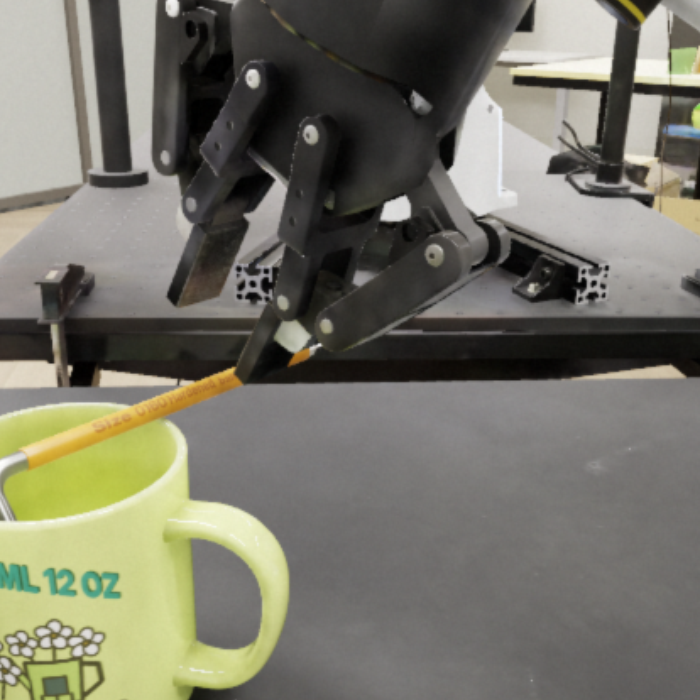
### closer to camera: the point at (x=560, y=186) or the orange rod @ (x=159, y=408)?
The orange rod @ (x=159, y=408).

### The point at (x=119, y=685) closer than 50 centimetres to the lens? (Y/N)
Y.

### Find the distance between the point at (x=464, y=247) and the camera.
22.9 centimetres.

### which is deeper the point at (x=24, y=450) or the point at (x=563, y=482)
The point at (x=563, y=482).

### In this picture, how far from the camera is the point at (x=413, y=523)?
42.9 centimetres.

